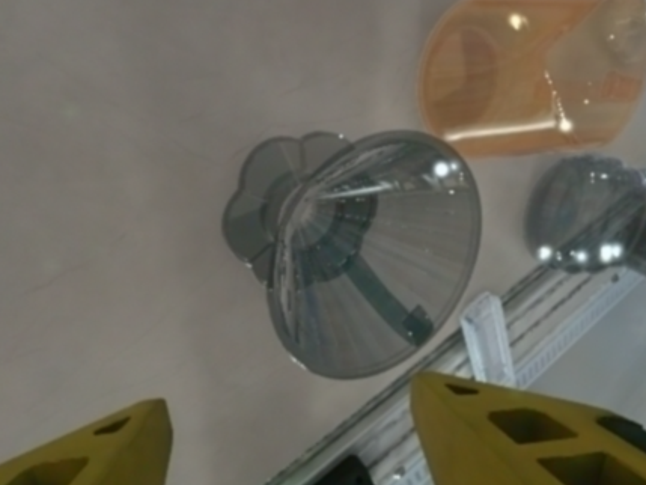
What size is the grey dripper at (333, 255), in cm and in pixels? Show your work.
Actual size: about 12.0 cm
Opposite edges: (236, 257), (478, 253)
Size in pixels = sqrt((478 - 236)^2 + (257 - 253)^2) = 242 px
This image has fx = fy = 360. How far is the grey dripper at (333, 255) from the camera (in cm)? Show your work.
Distance from the camera = focal length * actual size / size in pixels = 360 * 12.0 / 242 = 17.9 cm
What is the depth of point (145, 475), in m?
0.070
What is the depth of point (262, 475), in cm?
25.8
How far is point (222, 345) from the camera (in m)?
0.214
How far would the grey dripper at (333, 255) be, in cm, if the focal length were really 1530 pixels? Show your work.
Distance from the camera = focal length * actual size / size in pixels = 1530 * 12.0 / 242 = 75.9 cm
